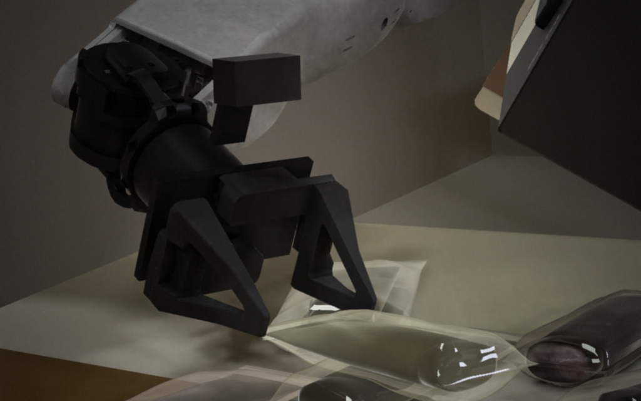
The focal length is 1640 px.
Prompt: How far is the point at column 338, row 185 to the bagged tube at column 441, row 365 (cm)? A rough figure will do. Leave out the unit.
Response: 19

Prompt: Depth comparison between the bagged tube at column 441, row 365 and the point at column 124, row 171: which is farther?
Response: point at column 124, row 171

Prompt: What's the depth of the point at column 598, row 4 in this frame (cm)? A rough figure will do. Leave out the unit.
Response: 42

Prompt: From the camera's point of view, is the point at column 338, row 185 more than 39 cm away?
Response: yes

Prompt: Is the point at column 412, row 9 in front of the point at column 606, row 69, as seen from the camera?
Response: no

